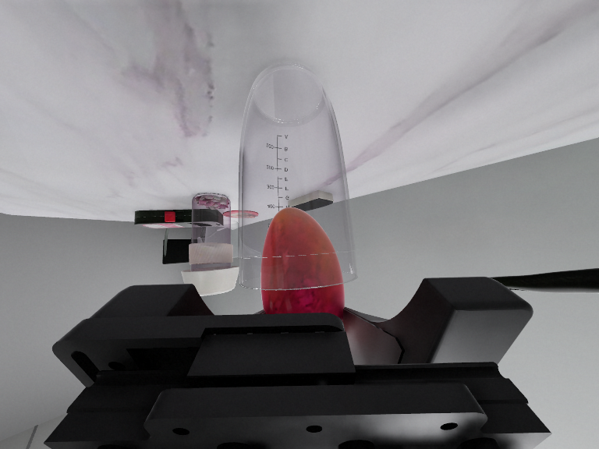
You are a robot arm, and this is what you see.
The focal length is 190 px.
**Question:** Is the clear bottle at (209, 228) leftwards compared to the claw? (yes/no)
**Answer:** Yes

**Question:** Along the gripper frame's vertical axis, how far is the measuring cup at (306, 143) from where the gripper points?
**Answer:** Up: 126 millimetres

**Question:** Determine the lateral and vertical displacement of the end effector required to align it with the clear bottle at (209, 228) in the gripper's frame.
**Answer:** Left: 188 millimetres, down: 41 millimetres

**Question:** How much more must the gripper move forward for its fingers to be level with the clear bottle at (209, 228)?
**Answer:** 235 millimetres

